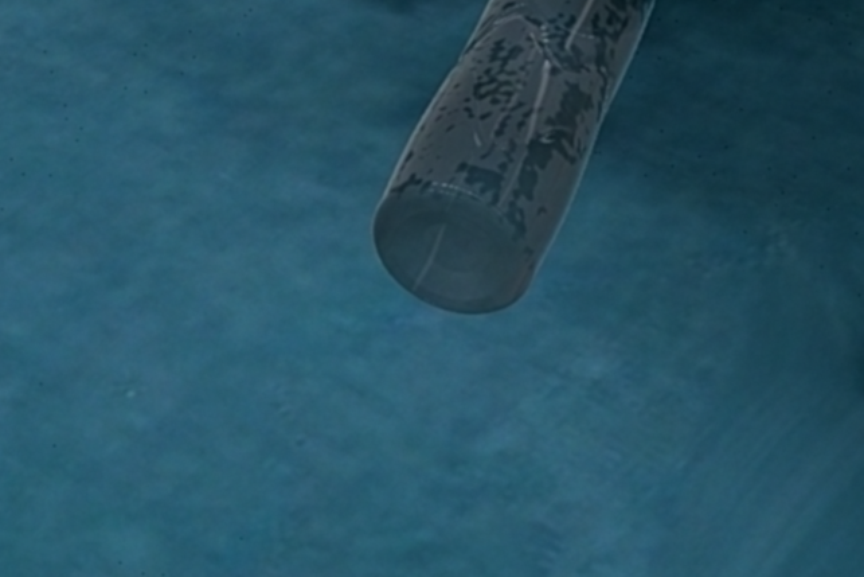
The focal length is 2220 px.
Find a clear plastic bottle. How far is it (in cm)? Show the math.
Location: (583, 12)
Endpoints: (447, 77), (591, 149)
Size in pixels = sqrt((591 - 447)^2 + (149 - 77)^2) = 161 px
Physical size: about 5.1 cm
Depth = focal length * physical size / size in pixels = 2220 * 5.1 / 161 = 70.3 cm
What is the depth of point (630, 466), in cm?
64.7
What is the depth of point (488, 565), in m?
0.62
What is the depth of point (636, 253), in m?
0.71
